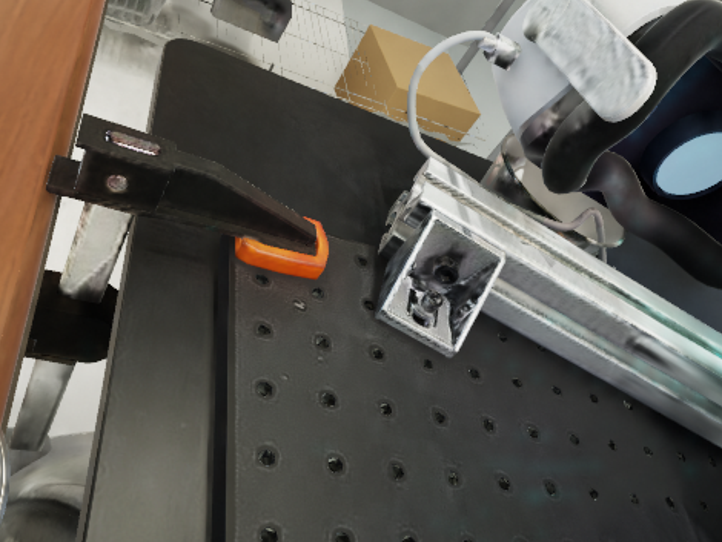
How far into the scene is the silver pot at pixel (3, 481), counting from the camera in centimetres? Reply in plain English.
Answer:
From where the picture was taken, the silver pot at pixel (3, 481) is about 11 cm away.
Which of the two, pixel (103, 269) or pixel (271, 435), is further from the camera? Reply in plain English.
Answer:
Of the pair pixel (103, 269) and pixel (271, 435), the one farther out is pixel (103, 269).
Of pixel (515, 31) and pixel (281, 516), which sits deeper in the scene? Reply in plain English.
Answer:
Seen from the camera, of pixel (515, 31) and pixel (281, 516) the further one is pixel (515, 31).
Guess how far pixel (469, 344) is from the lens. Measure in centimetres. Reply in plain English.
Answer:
The camera is separated from pixel (469, 344) by 30 cm.
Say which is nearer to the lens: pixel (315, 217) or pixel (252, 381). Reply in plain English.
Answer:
Of pixel (315, 217) and pixel (252, 381), the one in front from the camera's view is pixel (252, 381).
